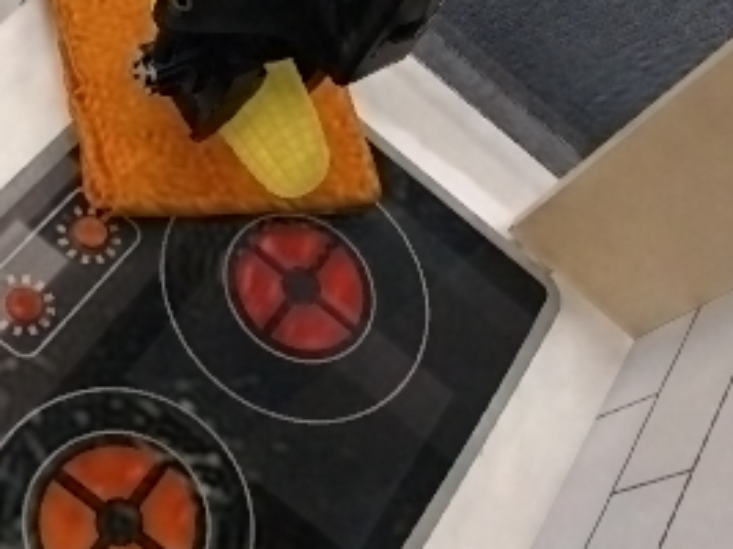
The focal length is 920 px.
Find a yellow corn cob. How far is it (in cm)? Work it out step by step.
Pixel: (286, 168)
Edge pixels: (236, 153), (318, 112)
Size in pixels = sqrt((318 - 236)^2 + (153 - 112)^2) = 92 px
Actual size ≈ 2.9 cm
Distance = focal length * actual size / size in pixels = 920 * 2.9 / 92 = 29.0 cm
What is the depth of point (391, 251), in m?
0.358
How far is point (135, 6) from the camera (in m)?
0.345
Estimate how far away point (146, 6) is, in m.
0.345
